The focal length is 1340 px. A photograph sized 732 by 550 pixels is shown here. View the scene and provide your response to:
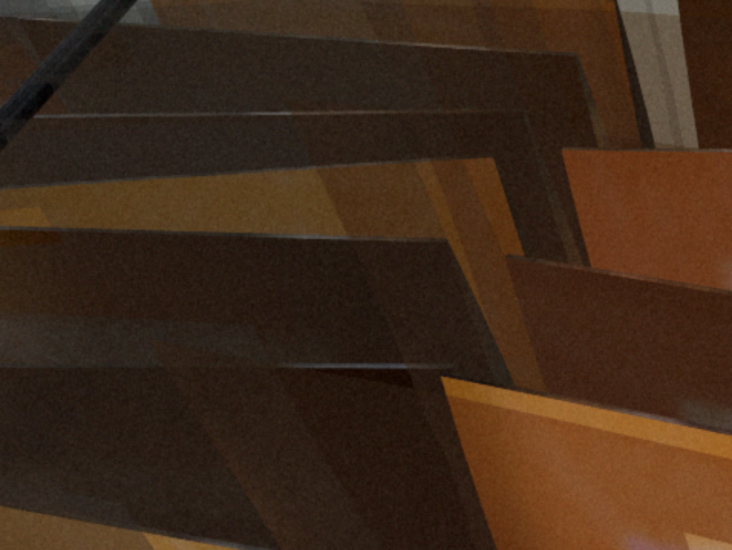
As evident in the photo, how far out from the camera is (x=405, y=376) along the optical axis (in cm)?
22.5

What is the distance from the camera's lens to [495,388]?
0.208 m

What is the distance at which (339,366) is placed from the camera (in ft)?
0.753

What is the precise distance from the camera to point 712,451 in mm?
191

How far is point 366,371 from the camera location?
22.7 centimetres
